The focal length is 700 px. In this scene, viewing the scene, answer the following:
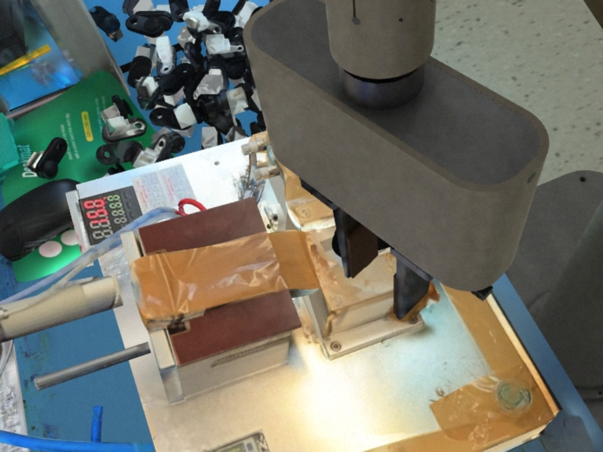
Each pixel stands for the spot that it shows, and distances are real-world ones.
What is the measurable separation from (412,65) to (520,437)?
414 mm

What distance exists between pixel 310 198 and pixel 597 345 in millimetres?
604

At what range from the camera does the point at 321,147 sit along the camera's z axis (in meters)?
0.333

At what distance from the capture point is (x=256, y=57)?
0.321 meters

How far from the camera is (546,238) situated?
1.253 meters

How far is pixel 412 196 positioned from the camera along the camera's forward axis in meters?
0.298

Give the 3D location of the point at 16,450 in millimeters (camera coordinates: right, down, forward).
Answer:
(-274, 215, 673)

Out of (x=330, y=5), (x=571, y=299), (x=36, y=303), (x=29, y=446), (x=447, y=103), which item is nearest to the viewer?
(x=330, y=5)

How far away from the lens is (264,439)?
499 mm

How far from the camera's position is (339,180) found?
0.343 meters

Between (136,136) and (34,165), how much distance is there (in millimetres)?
119

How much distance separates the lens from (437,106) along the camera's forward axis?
29.0 cm

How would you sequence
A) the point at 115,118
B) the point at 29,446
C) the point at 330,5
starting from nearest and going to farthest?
the point at 330,5, the point at 29,446, the point at 115,118

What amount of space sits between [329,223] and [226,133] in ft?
0.990

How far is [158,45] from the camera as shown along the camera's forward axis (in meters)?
0.825

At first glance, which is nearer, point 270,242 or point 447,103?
point 447,103

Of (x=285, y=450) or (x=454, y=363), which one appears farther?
(x=454, y=363)

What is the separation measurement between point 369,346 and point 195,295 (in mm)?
153

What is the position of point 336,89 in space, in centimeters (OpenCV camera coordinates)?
(1.5, -5.8, 30.1)

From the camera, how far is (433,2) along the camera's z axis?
0.258 m

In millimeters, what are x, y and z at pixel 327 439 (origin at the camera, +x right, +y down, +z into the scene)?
(18, 153, 505)

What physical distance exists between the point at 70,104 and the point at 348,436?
54.3cm

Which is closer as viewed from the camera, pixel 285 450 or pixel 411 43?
pixel 411 43
